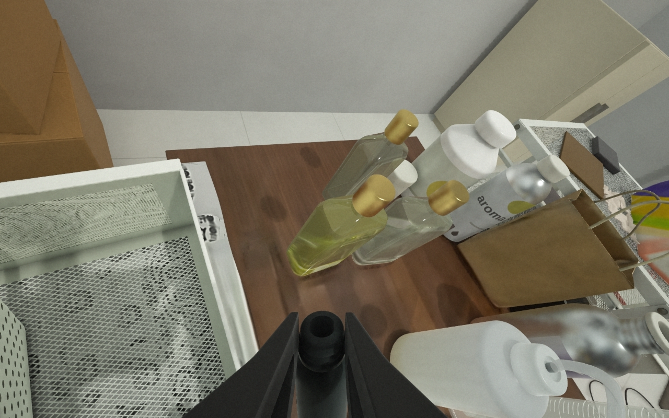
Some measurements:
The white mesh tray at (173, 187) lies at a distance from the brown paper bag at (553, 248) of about 18.0 inches.
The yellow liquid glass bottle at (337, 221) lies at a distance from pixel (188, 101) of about 33.3 inches.
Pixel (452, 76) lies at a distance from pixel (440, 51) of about 9.5 inches.
